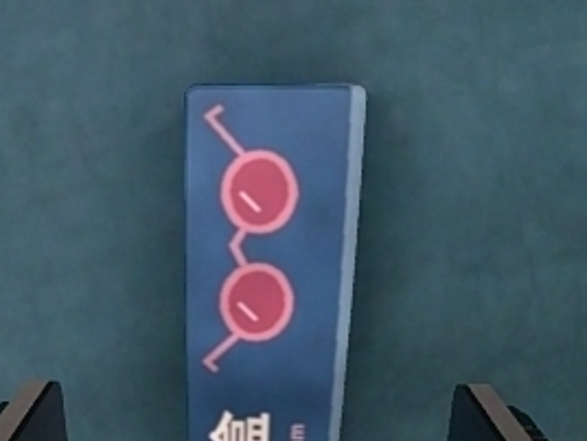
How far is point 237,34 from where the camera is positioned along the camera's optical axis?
21.0 centimetres

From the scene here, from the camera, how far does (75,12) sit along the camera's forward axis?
20.7 cm

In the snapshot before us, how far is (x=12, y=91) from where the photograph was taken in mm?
209

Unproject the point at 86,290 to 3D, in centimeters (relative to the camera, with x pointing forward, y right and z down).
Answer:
(22.0, -6.8, 2.2)

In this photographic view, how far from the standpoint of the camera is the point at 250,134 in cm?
17.9

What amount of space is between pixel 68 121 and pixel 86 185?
0.070 feet

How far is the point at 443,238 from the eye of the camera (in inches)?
8.79

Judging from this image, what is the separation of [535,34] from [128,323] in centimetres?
16.5

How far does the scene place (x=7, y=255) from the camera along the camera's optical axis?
217 millimetres

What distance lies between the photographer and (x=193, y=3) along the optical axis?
208 millimetres

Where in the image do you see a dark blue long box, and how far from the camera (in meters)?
[266,218], 0.183 meters

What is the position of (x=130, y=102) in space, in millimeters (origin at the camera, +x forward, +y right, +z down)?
(212, -51, -38)

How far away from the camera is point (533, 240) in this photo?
0.738 ft
